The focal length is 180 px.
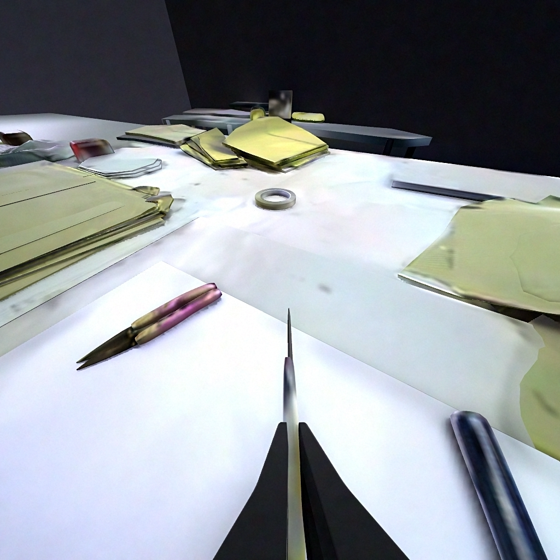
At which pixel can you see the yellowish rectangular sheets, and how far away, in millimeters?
(26,204), 335 millimeters

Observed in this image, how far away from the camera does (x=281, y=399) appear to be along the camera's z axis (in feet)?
0.38

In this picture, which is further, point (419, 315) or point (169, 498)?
point (419, 315)

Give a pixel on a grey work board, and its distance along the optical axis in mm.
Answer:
[281,278], 192 mm

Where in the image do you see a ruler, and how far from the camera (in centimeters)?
[431,189], 44.2 centimeters

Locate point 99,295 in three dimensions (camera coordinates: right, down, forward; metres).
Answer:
(-0.171, 0.015, 0.175)

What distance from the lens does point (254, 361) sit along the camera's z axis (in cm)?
13.1

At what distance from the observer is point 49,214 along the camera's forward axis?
1.016ft

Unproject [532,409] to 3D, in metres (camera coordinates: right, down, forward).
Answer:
(0.154, 0.079, 0.113)

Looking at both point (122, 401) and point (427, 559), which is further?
point (122, 401)

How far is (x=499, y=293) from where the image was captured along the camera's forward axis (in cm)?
18.5

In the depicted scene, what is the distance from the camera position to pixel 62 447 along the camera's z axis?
3.90 inches

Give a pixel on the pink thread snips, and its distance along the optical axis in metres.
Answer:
(136, 334), 0.142 metres

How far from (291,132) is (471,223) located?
82.2 centimetres

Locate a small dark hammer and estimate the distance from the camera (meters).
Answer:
(483, 449), 0.088 meters

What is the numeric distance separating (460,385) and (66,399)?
252mm

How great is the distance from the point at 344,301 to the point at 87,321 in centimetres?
22.1

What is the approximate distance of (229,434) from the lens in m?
0.10

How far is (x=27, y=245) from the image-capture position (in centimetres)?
25.0

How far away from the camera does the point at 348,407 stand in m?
0.11

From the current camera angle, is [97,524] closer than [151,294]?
Yes

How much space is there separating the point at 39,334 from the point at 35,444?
86 mm
